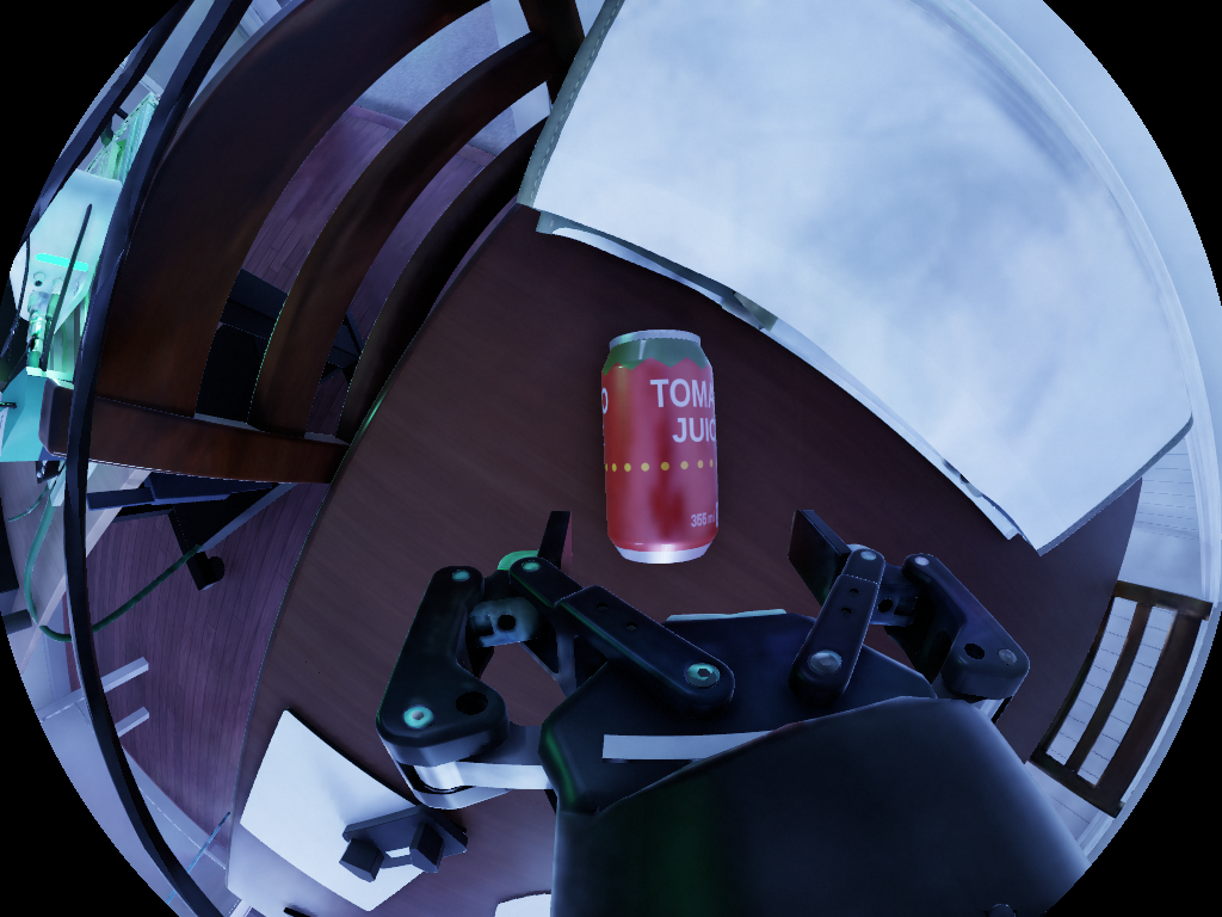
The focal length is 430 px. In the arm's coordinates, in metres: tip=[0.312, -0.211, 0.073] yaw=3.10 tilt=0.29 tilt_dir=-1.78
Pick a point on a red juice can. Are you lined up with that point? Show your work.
Red juice can: at (640, 514)
Going straight down, the gripper lands at: (658, 505)
Offset right in the image ≈ -0.009 m
Offset up in the image ≈ -0.005 m
Image right, in the arm's axes = (cos(yaw), sin(yaw)) = (cos(3.10), sin(3.10)) = (-0.999, 0.042)
Image up, in the arm's axes = (-sin(yaw), cos(yaw)) = (-0.042, -0.999)
Move = offset right × image right + offset up × image up = -0.009 × (-0.999, 0.042) + (-0.005) × (-0.042, -0.999) = (0.009, 0.005) m
Target = tip + move = (0.312, -0.211) + (0.009, 0.005) = (0.321, -0.206) m
Distance to move = √(0.009² + 0.005²) = 0.010 m
Lined up (within 0.02 m)? 0.010 < 0.02, so yes
